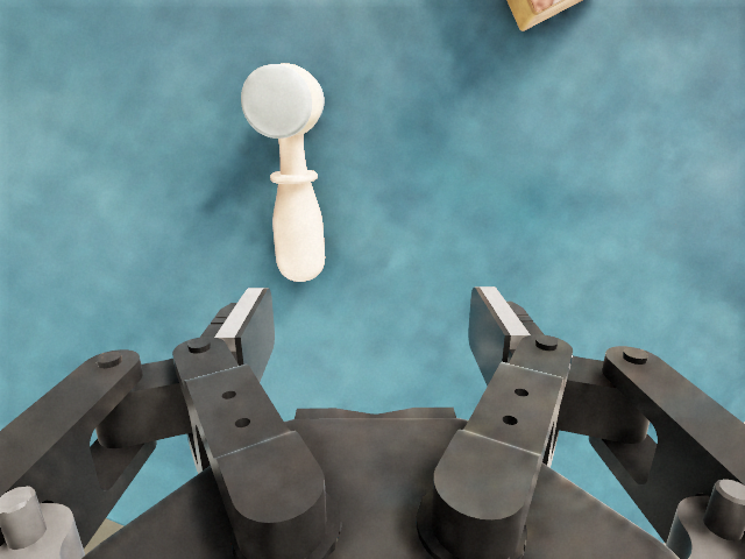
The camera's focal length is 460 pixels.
Query: Along the line the hand is pointing, how far ahead of the fingertips does the mallet seen at <272, 110> lie? Use a full sentence.
Result: The mallet seen at <272, 110> lies ahead of the gripper tips, along the gripper axis, by 9.1 centimeters.
Query: sideways move needed to align with the mallet seen at <272, 110>? Use a full sentence.
Result: Relative to the jaws, the side-to-side position of the mallet seen at <272, 110> is 4.5 centimeters left.
Query: Is the robot's tool lined up with the surface at <495, 183>, allowing 4 centimeters of error?
Result: Nope.
Query: After going 30 centimeters forward, am I still short of the surface at <688, 30>?
Result: Nope.
Query: After a 26 centimeters push forward along its pointing axis, is the end effector still shy of the surface at <495, 183>?
Result: Nope.
